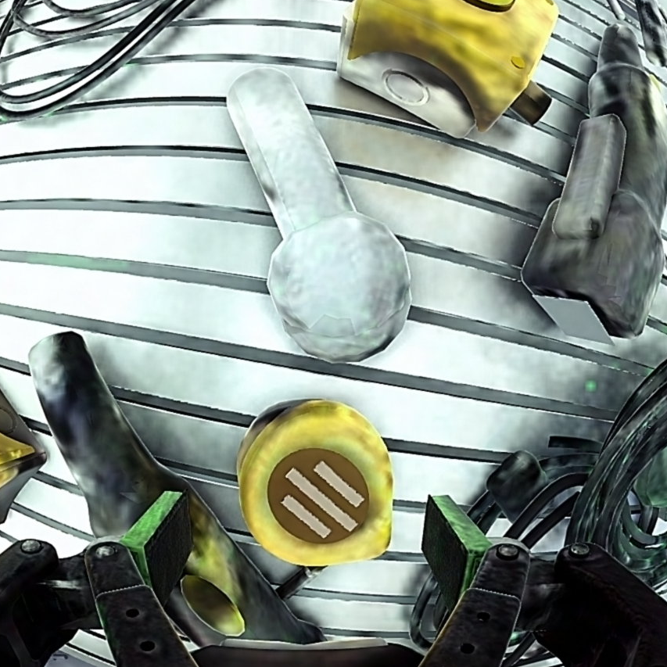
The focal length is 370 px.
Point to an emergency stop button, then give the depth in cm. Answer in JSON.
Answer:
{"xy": [422, 54], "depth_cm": 11.7}

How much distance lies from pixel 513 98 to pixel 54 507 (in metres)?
0.300

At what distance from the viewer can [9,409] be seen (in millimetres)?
146

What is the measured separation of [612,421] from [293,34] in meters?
0.279

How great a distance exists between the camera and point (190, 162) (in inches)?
6.17

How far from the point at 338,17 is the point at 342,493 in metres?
0.236

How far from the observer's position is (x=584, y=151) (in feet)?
0.423

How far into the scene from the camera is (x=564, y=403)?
0.575 ft

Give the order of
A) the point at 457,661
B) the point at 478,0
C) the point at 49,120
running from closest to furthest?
the point at 457,661
the point at 478,0
the point at 49,120

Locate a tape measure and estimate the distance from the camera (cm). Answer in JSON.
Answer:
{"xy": [286, 485], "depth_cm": 11.8}

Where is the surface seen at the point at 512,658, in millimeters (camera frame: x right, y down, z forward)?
(114, 193, 147)

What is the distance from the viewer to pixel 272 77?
13.0 cm

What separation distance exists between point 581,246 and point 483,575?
12.3 cm

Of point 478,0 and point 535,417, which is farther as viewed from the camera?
point 535,417

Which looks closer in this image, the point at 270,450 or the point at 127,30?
the point at 270,450

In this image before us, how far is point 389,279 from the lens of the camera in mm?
132

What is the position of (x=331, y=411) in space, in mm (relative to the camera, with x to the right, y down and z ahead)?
(0, 26, 125)

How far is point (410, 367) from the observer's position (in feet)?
0.538

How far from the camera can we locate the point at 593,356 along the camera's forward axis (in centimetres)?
17.6
